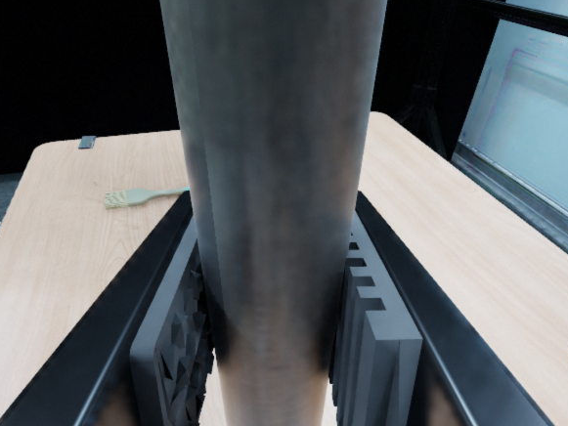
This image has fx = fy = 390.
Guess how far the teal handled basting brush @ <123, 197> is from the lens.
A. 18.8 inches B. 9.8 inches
A

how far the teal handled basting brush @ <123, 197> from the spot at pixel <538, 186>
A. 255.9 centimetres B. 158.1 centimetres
B

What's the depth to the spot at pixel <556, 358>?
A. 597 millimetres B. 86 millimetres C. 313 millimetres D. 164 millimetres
C

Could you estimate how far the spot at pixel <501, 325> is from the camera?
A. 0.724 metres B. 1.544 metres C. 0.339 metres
C

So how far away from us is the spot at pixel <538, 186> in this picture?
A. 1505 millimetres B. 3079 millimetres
A

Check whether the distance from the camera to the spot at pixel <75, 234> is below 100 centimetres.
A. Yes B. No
A

